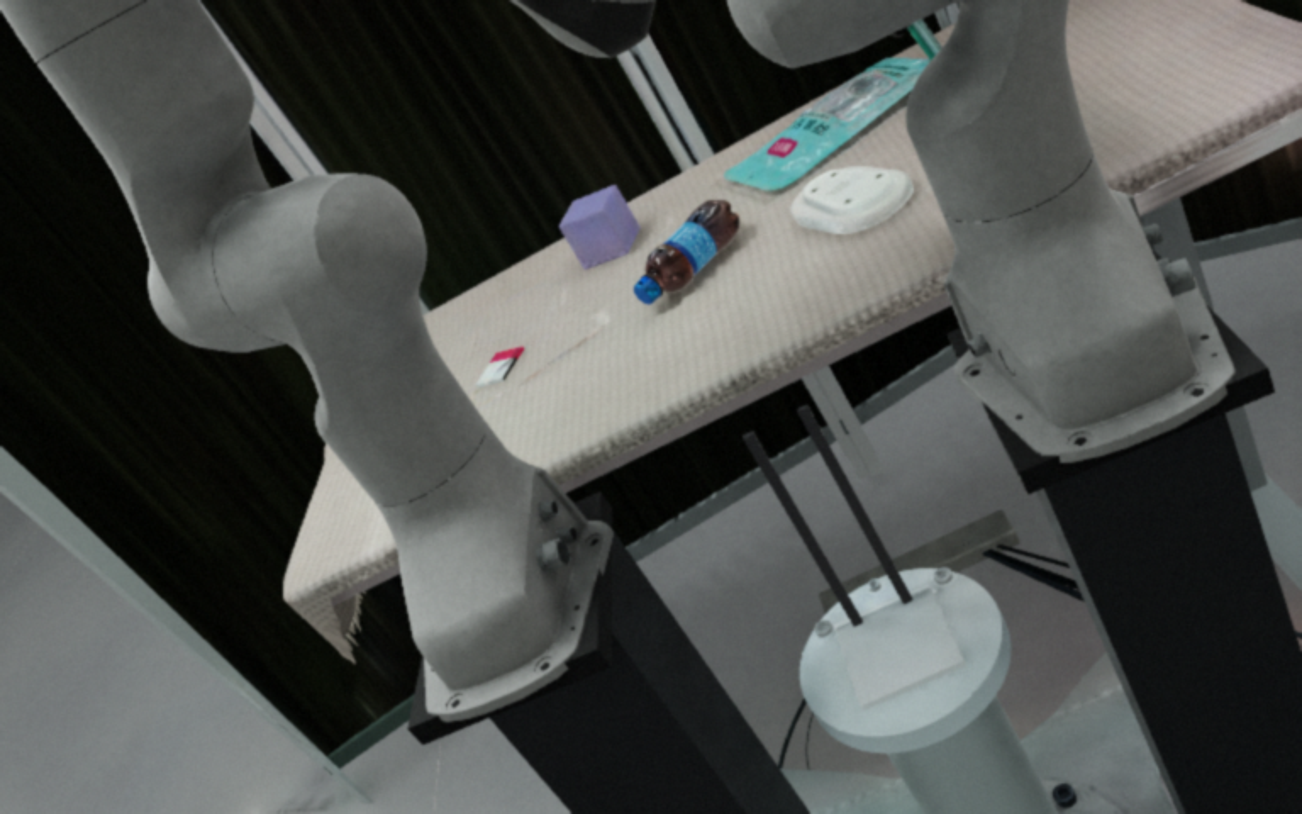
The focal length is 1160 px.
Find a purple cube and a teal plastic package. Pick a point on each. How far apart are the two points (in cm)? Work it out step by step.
Purple cube: at (594, 243), depth ≈ 149.9 cm
Teal plastic package: at (833, 116), depth ≈ 144.6 cm
Offset across the image ≈ 33.6 cm
Depth offset = 149.9 − 144.6 = 5.3 cm
Total distance = √(offset across the image² + depth offset²) = √(33.6² + 5.3²) = 34.0 cm
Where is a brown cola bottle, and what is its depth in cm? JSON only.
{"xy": [672, 272], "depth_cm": 129.9}
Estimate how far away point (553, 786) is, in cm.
105.0
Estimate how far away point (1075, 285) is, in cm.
77.9
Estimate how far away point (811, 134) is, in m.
1.443
